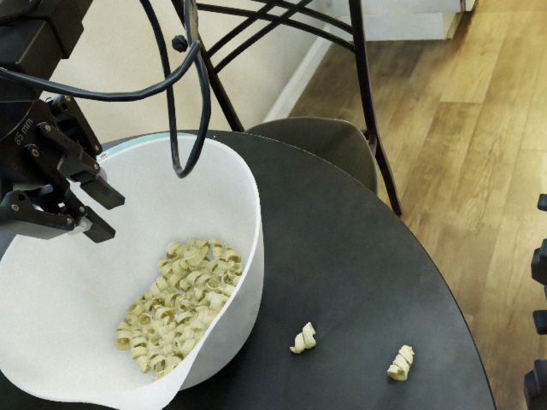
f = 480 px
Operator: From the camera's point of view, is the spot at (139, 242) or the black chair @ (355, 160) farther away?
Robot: the black chair @ (355, 160)
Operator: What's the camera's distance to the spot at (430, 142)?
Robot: roughly 65.8 inches
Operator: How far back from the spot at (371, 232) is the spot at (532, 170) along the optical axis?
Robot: roughly 34.9 inches
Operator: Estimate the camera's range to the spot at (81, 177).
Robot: roughly 16.6 inches
